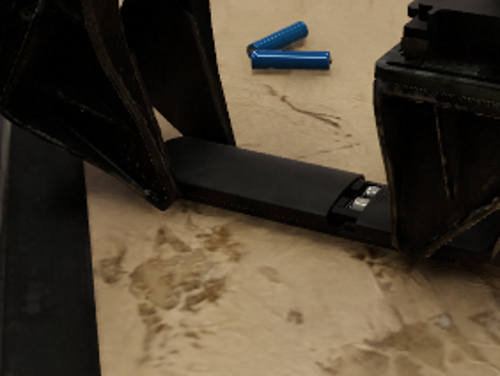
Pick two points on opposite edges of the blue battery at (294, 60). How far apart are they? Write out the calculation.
True size: about 4.5 cm
Endpoints: (250, 59), (331, 61)
Size in the image = sqrt((331 - 250)^2 + (61 - 59)^2) = 81 px
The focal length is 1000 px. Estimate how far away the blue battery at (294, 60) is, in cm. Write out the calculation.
Depth = focal length * true size / size in the image = 1000 * 4.5 / 81 = 55.6 cm
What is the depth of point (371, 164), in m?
0.46
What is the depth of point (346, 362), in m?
0.35
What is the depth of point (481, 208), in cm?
35.3
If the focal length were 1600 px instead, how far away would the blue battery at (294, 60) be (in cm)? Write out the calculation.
Depth = focal length * true size / size in the image = 1600 * 4.5 / 81 = 88.9 cm
